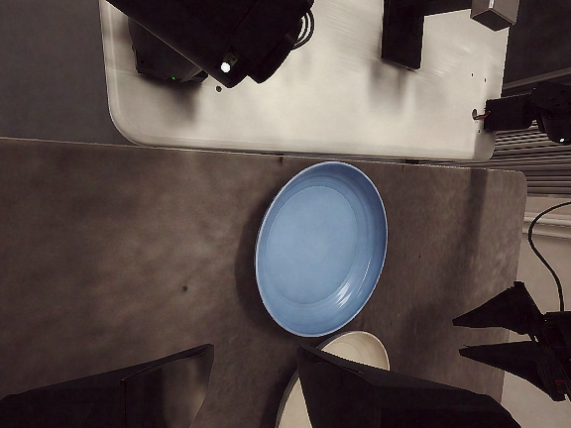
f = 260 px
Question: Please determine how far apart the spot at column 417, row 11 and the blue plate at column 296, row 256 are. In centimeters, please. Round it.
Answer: 33 cm

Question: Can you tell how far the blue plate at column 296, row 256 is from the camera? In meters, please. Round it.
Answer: 0.30 m

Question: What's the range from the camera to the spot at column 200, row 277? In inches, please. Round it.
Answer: 9 in

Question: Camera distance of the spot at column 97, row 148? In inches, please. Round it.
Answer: 7 in

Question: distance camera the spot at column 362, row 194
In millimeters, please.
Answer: 339 mm

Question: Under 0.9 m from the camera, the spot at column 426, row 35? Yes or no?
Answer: yes

